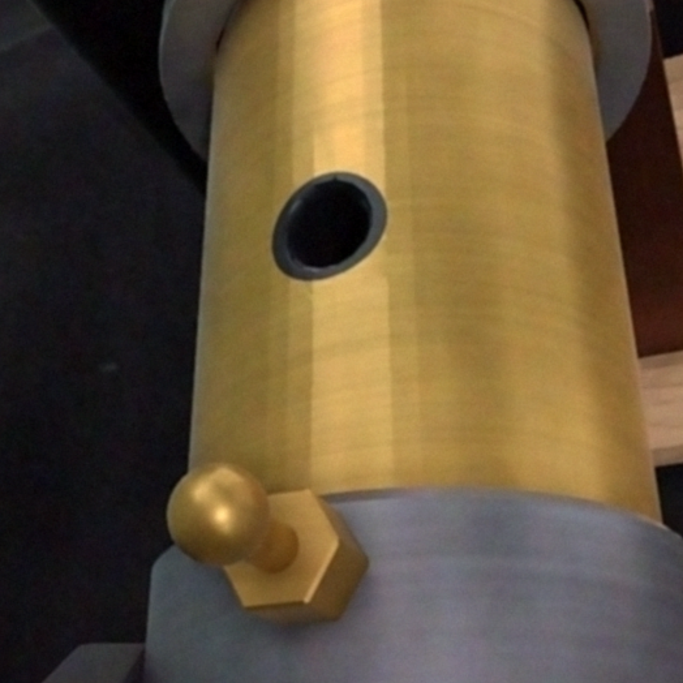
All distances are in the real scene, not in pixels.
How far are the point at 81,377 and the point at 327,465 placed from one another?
20.9 centimetres

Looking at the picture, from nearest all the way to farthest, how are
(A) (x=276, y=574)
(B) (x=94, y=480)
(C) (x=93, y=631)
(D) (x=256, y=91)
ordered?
1. (A) (x=276, y=574)
2. (D) (x=256, y=91)
3. (C) (x=93, y=631)
4. (B) (x=94, y=480)

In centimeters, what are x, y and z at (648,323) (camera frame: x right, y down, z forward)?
(5.9, -0.3, 19.1)

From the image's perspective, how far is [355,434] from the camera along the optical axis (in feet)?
0.282

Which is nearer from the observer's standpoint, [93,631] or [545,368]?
[545,368]

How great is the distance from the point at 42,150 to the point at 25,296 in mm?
59

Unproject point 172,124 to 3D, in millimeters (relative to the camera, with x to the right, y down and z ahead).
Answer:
(-28, -36, 167)

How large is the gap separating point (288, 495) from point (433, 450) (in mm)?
15

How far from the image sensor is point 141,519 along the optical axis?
0.251m

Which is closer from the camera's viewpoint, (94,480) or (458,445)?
(458,445)

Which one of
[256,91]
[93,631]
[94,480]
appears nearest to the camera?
[256,91]

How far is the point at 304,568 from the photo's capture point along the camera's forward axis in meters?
0.072

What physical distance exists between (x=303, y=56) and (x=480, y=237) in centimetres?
3.1

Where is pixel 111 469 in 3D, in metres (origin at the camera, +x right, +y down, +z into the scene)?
(-0.061, 0.034, 0.262)

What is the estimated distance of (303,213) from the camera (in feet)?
0.332

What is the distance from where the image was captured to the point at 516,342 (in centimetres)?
9.1

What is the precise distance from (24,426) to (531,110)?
214 mm

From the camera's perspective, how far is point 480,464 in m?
0.084

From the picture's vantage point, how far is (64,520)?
0.261 m

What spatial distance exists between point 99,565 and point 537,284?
18.5 centimetres

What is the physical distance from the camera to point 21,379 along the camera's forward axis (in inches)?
11.45

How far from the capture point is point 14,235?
1.059ft

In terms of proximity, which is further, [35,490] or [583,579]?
[35,490]
